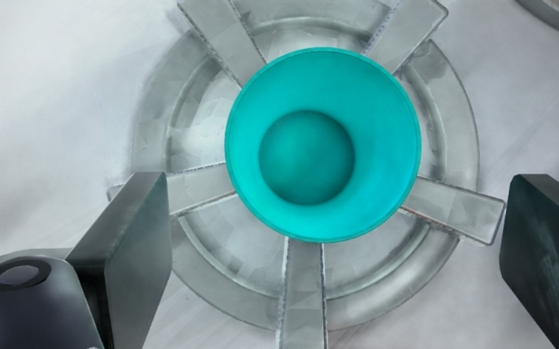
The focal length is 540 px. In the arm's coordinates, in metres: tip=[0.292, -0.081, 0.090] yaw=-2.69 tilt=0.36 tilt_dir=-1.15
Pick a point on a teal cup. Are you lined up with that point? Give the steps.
Teal cup: at (327, 145)
Where the gripper would land: (309, 199)
Error right in the image ≈ 0.007 m
Error up in the image ≈ 0.020 m
Image right, in the arm's axes = (cos(yaw), sin(yaw)) = (cos(-2.69), sin(-2.69)) = (-0.900, -0.436)
Image up, in the arm's axes = (-sin(yaw), cos(yaw)) = (0.436, -0.900)
Move = error right × image right + error up × image up = 0.007 × (-0.900, -0.436) + 0.020 × (0.436, -0.900) = (0.002, -0.021) m
Goal = tip + move = (0.292, -0.081) + (0.002, -0.021) = (0.294, -0.102) m
Length of the move = √(0.002² + (-0.021)²) = 0.021 m
Lined up (within 0.02 m)? 0.021 ≥ 0.02, so no
